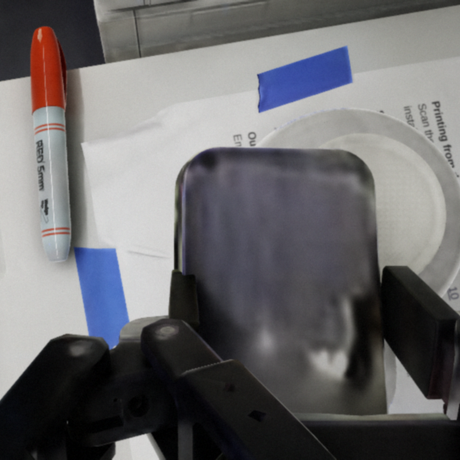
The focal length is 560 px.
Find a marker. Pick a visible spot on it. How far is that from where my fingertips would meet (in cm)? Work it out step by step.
Where the fingertips would meet: pixel (285, 290), depth: about 17.2 cm
Marker: pixel (50, 150), depth: about 31.2 cm
Ahead = object depth - fingertip depth = 31.2 - 17.2 = 14.0 cm
Right of the fingertips: about -10.6 cm
Down from the fingertips: about -6.3 cm
Total distance = sqrt(ahead^2 + right^2 + down^2) = sqrt(14.0^2 + (-10.6)^2 + (-6.3)^2) = 18.7 cm
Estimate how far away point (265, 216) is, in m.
0.16
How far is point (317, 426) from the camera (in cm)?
9.5
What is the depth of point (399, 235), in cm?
23.7
